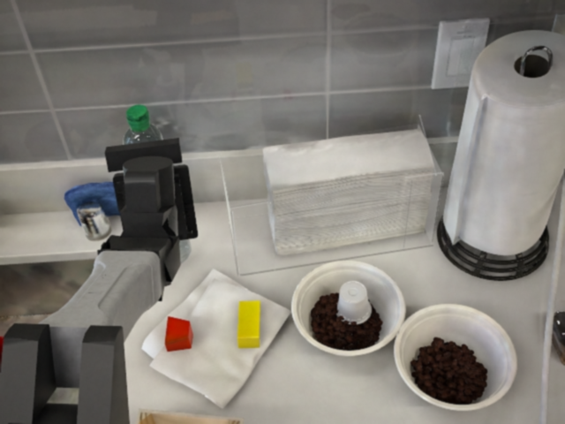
Between point [135, 207] and point [94, 55], the one more in the foreground is point [135, 207].
The 3D distance between the clear holder at [253, 196] and the small white plastic cup at [357, 293] comes to 0.247 m.
The distance between the camera and the clear holder at [253, 196] comes out to 1.131 m.
